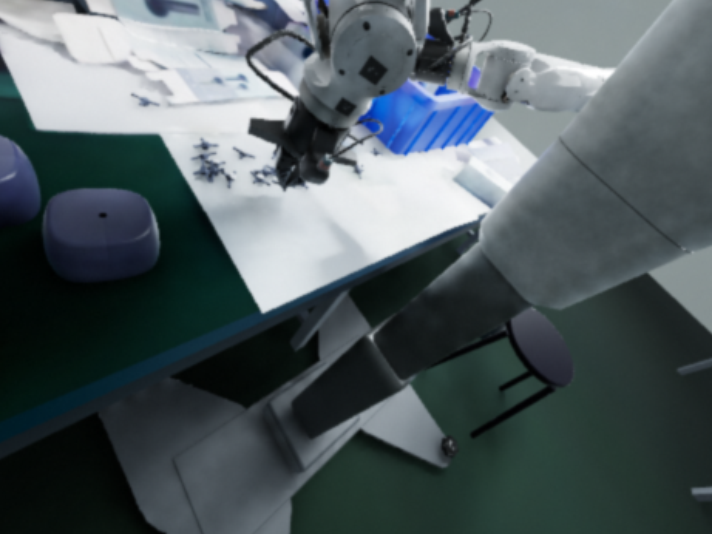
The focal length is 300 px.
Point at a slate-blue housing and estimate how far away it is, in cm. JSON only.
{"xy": [91, 244], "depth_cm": 27.1}
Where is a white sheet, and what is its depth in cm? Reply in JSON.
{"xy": [44, 91], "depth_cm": 40.3}
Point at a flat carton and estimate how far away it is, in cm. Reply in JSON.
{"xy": [252, 85], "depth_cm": 63.4}
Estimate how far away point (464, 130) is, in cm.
102.6
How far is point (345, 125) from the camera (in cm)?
34.2
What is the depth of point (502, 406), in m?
1.403
